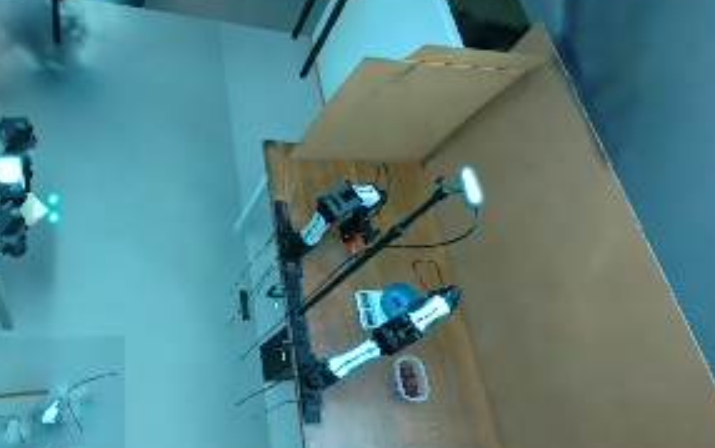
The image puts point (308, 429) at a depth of 1.63 m.
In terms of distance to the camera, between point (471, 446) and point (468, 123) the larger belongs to point (468, 123).
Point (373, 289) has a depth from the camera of 2.06 m.
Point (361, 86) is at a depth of 1.87 m.
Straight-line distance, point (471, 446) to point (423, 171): 1.26 m.
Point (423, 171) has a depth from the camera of 2.55 m.
